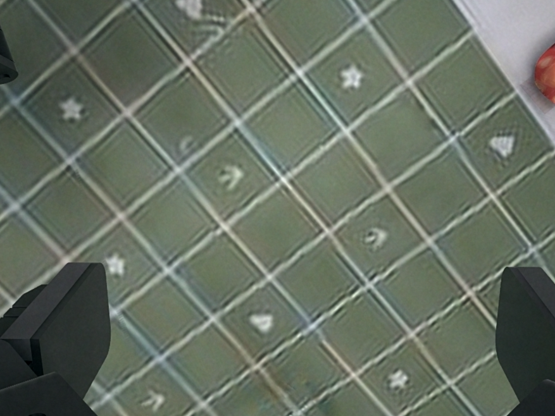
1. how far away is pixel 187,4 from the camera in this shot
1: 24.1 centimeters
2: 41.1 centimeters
2
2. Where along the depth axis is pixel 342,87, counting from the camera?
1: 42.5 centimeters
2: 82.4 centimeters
1
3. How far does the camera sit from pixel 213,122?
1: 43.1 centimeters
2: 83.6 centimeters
1
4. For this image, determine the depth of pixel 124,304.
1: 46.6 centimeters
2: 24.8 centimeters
1
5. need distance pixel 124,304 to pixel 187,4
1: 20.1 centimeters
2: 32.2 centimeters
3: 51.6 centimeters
1
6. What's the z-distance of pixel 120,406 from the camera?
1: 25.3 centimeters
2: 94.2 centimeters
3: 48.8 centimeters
3
